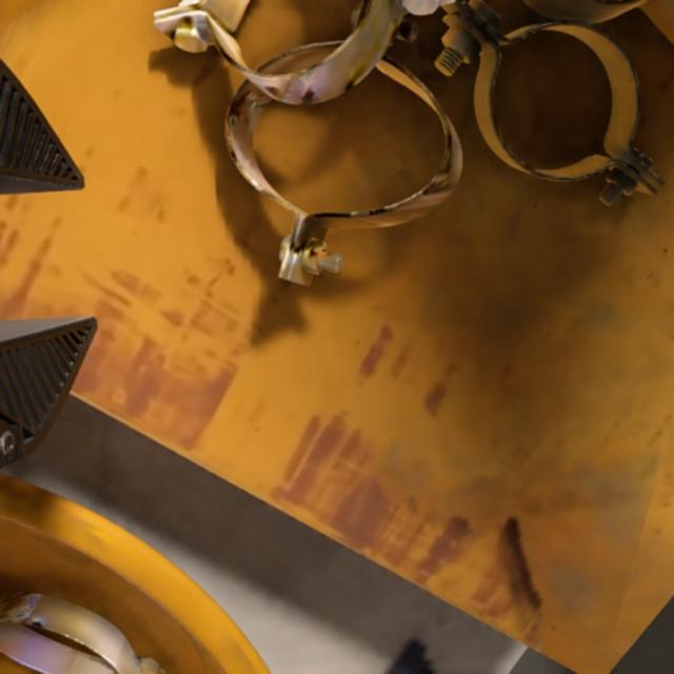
**Question:** If the end effector should aim straight at the metal pipe clamp located at (478, 23), what in-plane move is needed?
a. left: 11.6 cm, then down: 7.2 cm b. right: 11.6 cm, then up: 7.2 cm c. right: 11.6 cm, then down: 7.2 cm d. left: 11.6 cm, then up: 7.2 cm
**Answer:** b

**Question:** Which one's closer to the fingers, pixel (503, 80) or the metal clamp located at (214, 27)?
a. pixel (503, 80) b. the metal clamp located at (214, 27)
**Answer:** b

**Question:** how far to pixel (135, 520) from the fingertips
a. 43.4 cm b. 26.9 cm c. 112.9 cm d. 70.0 cm
**Answer:** b

